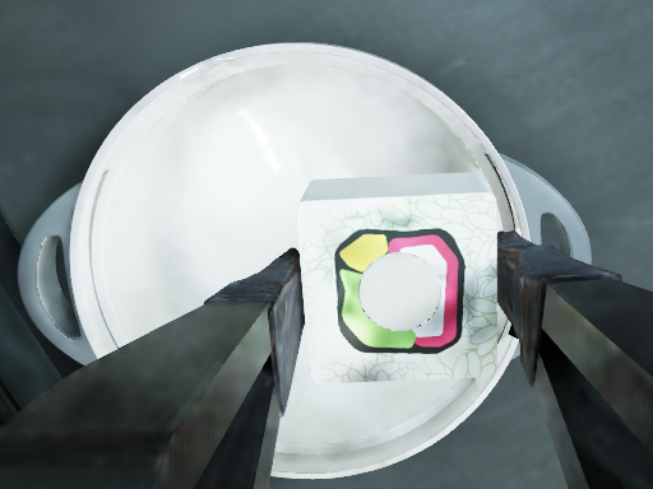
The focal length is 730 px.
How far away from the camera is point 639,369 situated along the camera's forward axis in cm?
8.2

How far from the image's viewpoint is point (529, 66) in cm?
22.2

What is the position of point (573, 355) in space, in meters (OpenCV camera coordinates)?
(0.037, 0.017, 0.106)

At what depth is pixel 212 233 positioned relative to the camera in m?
0.24

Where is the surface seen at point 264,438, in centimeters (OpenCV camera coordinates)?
(-1.0, 3.2, 12.0)

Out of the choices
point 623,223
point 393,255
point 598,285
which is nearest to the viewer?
point 598,285

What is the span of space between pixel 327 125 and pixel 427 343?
107 millimetres

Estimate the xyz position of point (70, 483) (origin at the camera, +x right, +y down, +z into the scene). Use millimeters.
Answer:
(-25, 24, 75)

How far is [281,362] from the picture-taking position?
12.8cm

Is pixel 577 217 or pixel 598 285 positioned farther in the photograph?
pixel 577 217

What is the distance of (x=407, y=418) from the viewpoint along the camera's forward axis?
207mm

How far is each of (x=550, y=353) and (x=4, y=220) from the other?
195 mm

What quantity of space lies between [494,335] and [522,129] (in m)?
0.11

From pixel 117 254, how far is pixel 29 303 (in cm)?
2.6

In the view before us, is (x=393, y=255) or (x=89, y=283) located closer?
(x=393, y=255)

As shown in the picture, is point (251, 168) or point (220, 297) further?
point (251, 168)

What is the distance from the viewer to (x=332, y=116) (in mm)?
228

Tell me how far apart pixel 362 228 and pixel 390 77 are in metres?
0.06

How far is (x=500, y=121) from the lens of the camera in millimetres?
228

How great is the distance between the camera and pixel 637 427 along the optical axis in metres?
0.09

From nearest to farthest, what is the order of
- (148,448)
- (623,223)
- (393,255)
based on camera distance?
(148,448), (393,255), (623,223)

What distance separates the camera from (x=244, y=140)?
233mm

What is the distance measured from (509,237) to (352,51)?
0.06 metres
